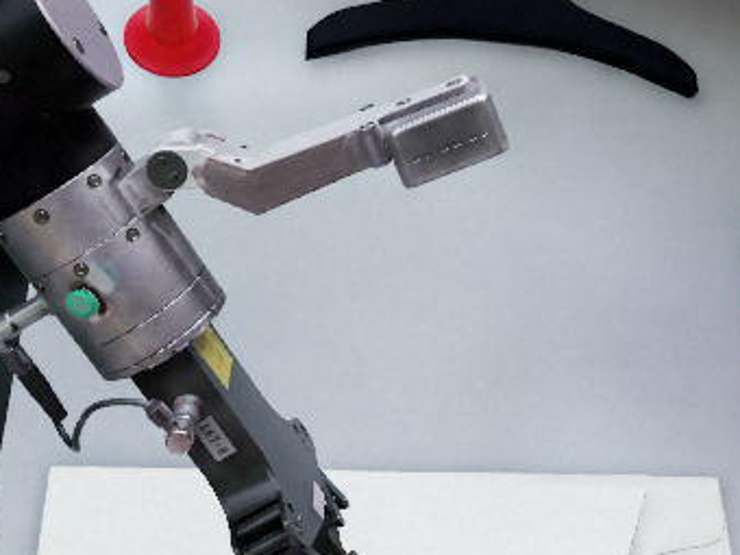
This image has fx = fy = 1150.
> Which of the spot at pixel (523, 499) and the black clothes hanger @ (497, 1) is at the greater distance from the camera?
black clothes hanger @ (497, 1)
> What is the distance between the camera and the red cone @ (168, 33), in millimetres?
807
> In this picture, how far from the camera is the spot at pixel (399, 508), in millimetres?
691
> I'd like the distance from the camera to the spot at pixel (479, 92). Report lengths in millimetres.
411
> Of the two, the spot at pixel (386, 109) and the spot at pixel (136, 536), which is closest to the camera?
spot at pixel (386, 109)
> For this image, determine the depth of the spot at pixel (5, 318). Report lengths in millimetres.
453
